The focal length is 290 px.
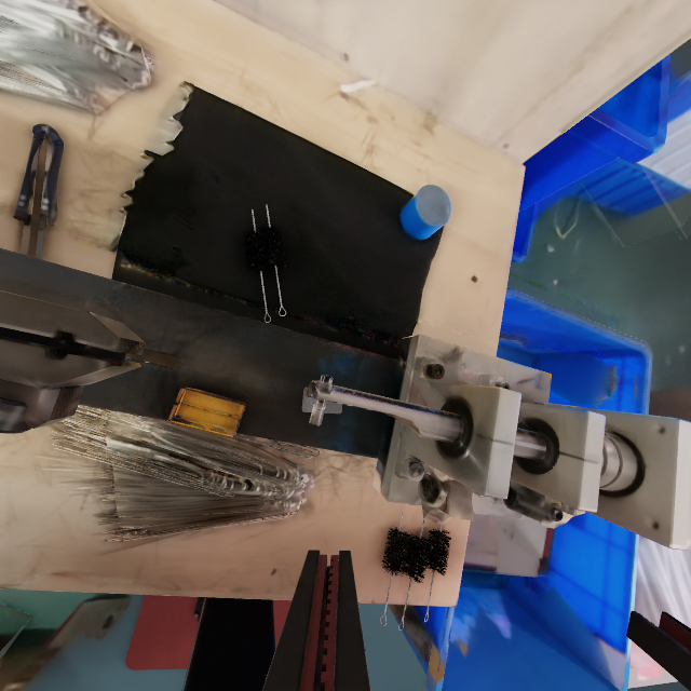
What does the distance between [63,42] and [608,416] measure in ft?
1.866

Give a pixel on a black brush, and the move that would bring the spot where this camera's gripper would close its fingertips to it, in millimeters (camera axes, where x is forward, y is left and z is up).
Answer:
[419, 543], offset (215, -90, -131)

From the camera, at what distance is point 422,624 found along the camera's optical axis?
0.491m

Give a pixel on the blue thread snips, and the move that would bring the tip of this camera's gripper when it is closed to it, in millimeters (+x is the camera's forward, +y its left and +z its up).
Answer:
(49, 200), offset (147, 258, 221)

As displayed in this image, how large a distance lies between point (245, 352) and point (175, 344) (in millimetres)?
57

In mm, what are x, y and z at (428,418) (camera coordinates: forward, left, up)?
(177, -51, -45)

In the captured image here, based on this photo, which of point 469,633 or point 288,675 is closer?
point 288,675

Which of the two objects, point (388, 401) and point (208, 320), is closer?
point (388, 401)

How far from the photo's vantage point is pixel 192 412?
24.1 centimetres

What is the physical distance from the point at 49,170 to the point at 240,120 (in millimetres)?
183

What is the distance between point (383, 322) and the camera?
1.124 ft

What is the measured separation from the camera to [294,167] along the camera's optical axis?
32.7 centimetres

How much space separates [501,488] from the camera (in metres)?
0.159

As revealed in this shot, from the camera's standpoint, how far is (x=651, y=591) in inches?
28.27

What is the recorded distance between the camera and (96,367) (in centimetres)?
12.5

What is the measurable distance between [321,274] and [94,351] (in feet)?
0.738

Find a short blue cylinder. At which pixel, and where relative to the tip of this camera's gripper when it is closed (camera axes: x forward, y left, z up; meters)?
(417,225), offset (0.228, -0.090, 0.233)

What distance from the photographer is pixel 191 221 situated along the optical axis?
0.292 meters

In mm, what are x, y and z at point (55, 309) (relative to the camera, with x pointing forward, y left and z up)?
(125, 126, 16)

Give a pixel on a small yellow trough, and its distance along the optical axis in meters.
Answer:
[224,409], 0.248 meters

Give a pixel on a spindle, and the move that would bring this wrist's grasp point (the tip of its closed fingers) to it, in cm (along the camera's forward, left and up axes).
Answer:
[452,422], offset (7.2, -7.4, 4.3)

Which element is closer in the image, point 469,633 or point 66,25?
point 66,25
